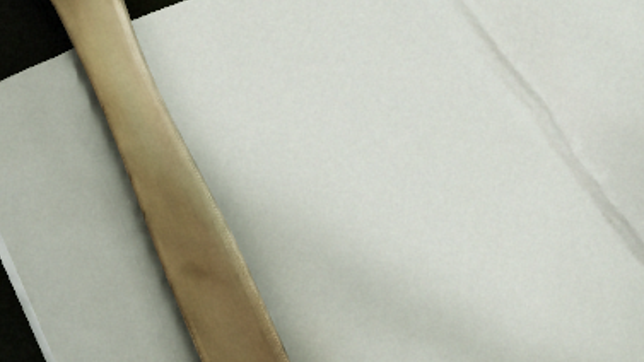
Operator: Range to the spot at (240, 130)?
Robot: About 21 cm
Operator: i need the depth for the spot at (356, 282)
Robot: About 21 cm
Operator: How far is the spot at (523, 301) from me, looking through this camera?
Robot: About 21 cm
